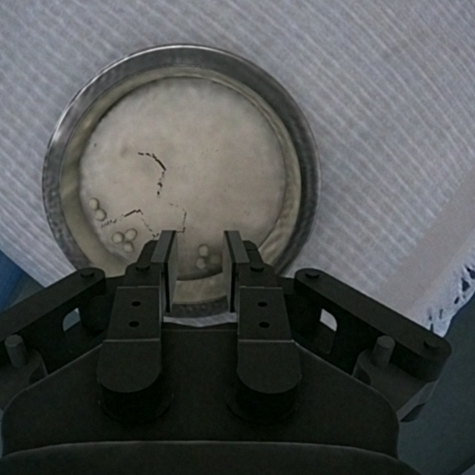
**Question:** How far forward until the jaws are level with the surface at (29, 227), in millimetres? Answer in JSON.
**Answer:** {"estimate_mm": 50}

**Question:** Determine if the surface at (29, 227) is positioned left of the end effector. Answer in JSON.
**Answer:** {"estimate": true}

